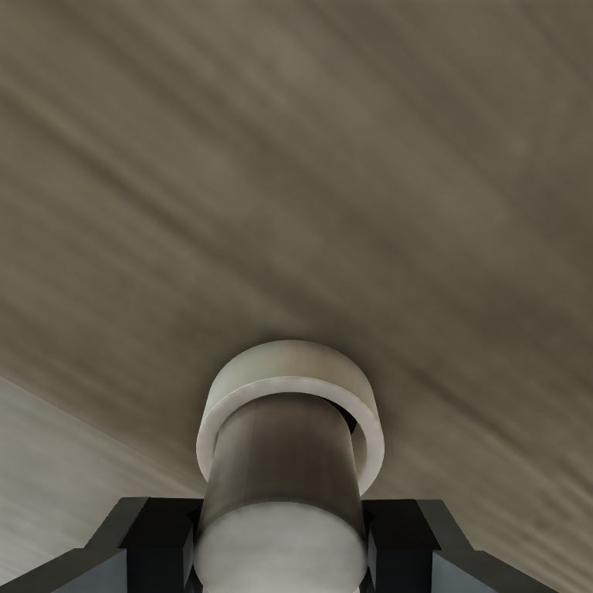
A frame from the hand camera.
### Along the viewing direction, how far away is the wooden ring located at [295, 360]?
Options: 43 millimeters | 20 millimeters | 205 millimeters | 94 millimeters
94 millimeters

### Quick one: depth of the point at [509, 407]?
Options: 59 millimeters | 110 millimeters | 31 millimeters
110 millimeters

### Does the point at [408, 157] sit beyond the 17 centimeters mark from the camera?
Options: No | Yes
No

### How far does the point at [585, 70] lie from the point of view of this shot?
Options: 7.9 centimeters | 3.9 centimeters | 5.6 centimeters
7.9 centimeters

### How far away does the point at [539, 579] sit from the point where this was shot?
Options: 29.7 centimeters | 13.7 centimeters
13.7 centimeters

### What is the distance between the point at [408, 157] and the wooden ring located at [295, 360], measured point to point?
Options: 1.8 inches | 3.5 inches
1.8 inches

